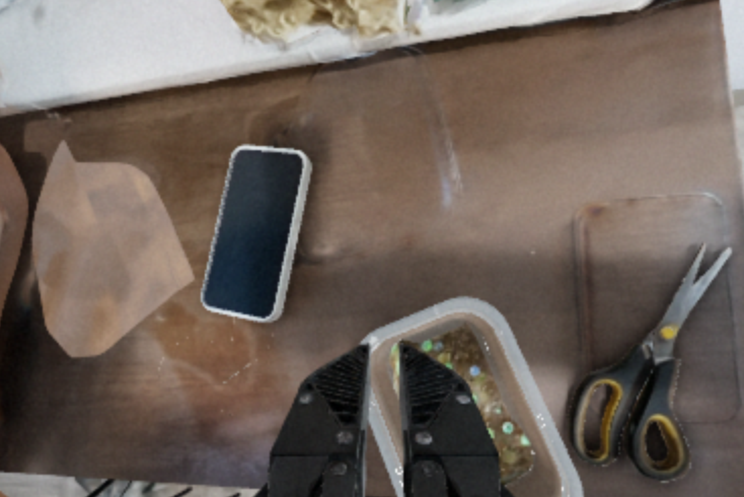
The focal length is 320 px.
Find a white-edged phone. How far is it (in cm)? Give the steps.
Pixel: (240, 238)
Edge pixels: (238, 316), (275, 148)
Size in pixels = √((275 - 238)² + (316 - 148)²) = 172 px
True size ≈ 15.8 cm
Distance = focal length × true size / size in pixels = 320 × 15.8 / 172 = 29.4 cm
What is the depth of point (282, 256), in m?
0.286
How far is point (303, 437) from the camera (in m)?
0.092
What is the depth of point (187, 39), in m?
0.286
